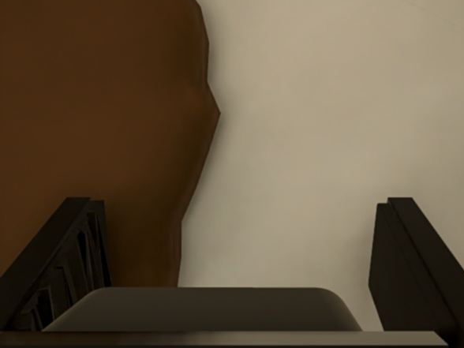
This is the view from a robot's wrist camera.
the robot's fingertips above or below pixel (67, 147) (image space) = below
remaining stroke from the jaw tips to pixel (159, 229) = 2.0 cm
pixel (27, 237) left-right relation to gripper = left
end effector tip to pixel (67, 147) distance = 6.0 cm
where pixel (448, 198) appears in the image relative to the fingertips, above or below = above
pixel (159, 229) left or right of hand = left
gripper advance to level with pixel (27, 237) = 0.9 cm
